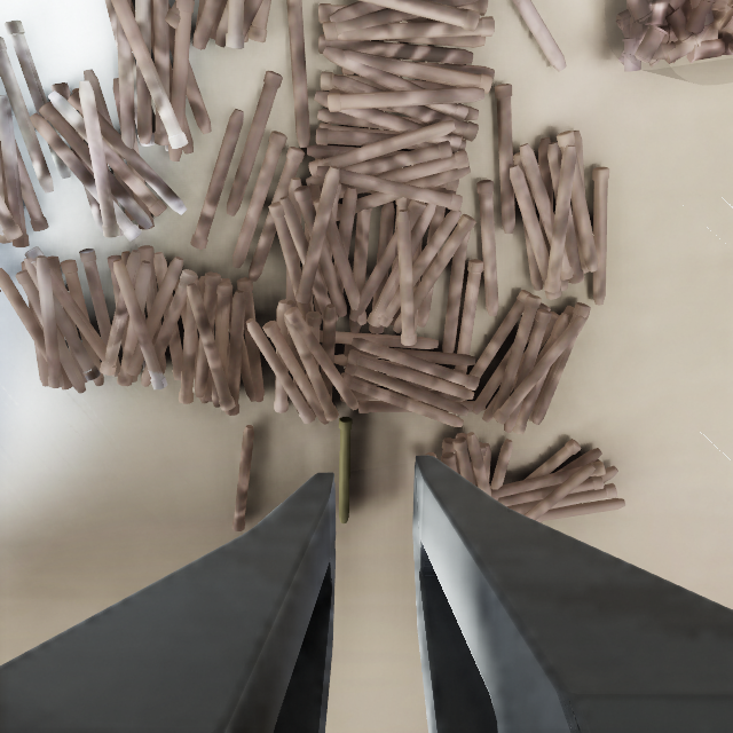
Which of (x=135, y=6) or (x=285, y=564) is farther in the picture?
(x=135, y=6)

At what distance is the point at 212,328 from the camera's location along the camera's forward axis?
0.11 meters

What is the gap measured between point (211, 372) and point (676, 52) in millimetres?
77

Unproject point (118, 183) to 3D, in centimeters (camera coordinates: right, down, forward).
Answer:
(-3.4, -2.5, 10.1)

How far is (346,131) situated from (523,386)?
1.76 inches

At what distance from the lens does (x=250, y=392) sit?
0.12 meters

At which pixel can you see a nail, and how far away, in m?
[105, 211], 0.100 m

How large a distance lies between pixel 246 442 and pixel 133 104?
5.3 cm

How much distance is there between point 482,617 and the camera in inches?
2.39

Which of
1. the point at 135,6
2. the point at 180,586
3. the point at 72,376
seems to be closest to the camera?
the point at 180,586

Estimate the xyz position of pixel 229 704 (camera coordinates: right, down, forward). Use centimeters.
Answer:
(-0.8, 2.0, 4.5)

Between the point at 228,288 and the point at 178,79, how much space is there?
2.8 centimetres

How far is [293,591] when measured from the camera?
68 mm

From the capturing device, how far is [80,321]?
0.11 m

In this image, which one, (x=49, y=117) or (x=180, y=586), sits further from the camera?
(x=49, y=117)

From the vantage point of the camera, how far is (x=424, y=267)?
0.10 meters

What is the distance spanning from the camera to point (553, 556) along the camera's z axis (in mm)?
64

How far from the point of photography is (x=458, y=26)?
9.3 centimetres
